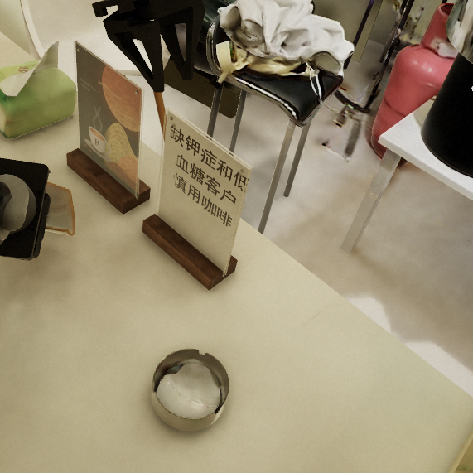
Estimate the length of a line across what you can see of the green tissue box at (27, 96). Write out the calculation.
Actual size ~ 10.0 cm
Endpoints: (14, 64), (40, 128)
Size in pixels = sqrt((40 - 14)**2 + (128 - 64)**2) = 69 px
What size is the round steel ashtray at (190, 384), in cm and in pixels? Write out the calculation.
Actual size ~ 8.6 cm
Endpoints: (190, 348), (190, 430)
Size in pixels = 430 - 348 = 82 px
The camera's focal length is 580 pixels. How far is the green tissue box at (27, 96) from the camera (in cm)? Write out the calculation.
Distance from the camera = focal length * actual size / size in pixels = 580 * 10.0 / 69 = 84.1 cm
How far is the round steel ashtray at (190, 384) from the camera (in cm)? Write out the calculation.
Distance from the camera = focal length * actual size / size in pixels = 580 * 8.6 / 82 = 60.8 cm
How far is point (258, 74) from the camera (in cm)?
171.2
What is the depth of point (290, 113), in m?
1.66
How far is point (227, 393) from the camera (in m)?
0.61
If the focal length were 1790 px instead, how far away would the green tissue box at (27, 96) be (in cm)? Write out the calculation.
Distance from the camera = focal length * actual size / size in pixels = 1790 * 10.0 / 69 = 259.4 cm
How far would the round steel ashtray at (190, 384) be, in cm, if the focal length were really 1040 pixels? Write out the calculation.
Distance from the camera = focal length * actual size / size in pixels = 1040 * 8.6 / 82 = 109.1 cm
